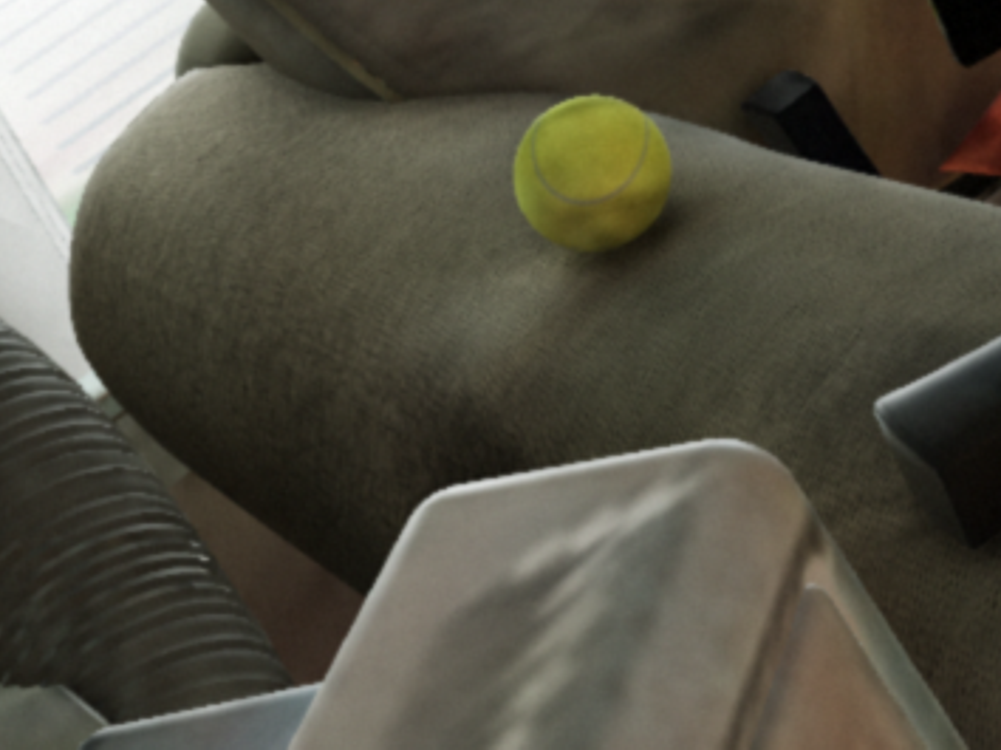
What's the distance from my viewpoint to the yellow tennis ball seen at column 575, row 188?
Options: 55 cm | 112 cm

112 cm

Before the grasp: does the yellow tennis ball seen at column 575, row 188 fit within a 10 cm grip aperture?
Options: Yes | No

Yes

